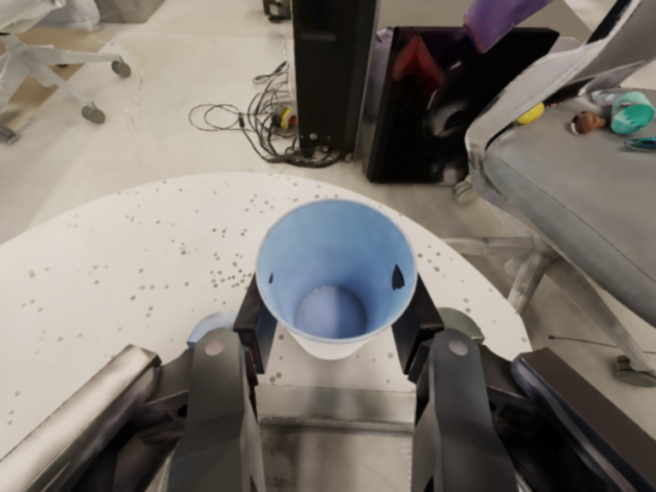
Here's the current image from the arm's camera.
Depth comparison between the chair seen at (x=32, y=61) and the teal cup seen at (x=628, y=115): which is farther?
In this photo, of the chair seen at (x=32, y=61) and the teal cup seen at (x=628, y=115), the more distant one is the chair.
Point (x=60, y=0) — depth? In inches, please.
From the viewpoint of this photo, point (x=60, y=0) is 41.2 in away.
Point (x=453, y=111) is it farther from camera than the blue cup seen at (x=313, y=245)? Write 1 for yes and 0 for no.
1
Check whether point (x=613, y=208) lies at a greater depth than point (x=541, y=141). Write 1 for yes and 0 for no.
0
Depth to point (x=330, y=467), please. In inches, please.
The distance from the camera to point (x=330, y=467) is 7.2 in.
